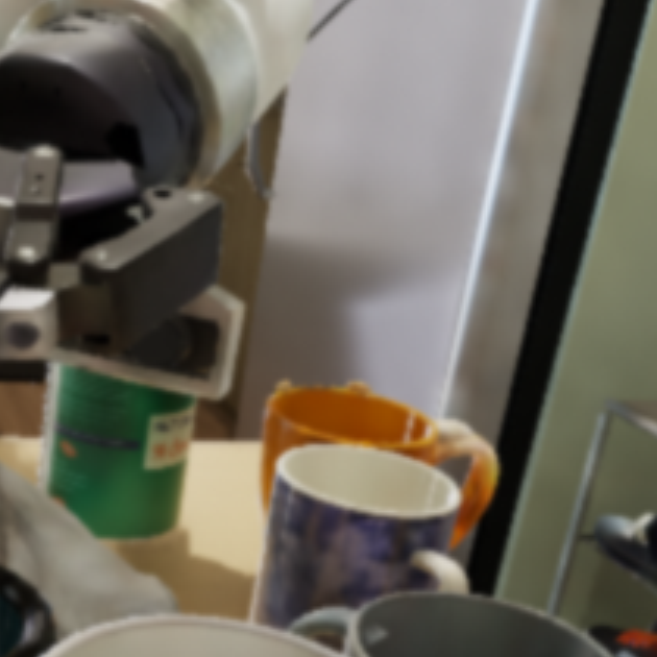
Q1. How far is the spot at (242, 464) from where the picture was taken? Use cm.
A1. 75 cm

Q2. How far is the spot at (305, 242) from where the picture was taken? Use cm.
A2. 209 cm

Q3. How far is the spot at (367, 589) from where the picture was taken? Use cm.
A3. 47 cm

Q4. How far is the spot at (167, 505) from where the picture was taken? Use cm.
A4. 61 cm

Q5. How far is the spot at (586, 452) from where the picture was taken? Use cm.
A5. 175 cm

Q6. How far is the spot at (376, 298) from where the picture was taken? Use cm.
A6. 184 cm

